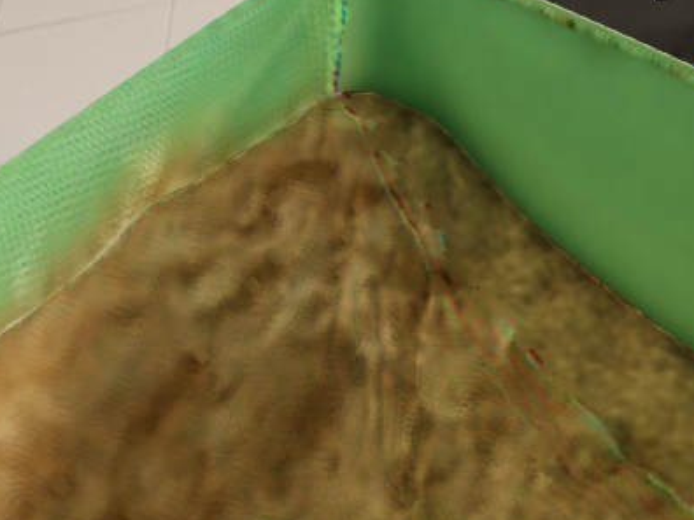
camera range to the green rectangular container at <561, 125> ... 15.9 centimetres
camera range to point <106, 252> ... 16.6 centimetres
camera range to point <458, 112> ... 17.7 centimetres
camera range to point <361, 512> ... 16.3 centimetres
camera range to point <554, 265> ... 17.5 centimetres
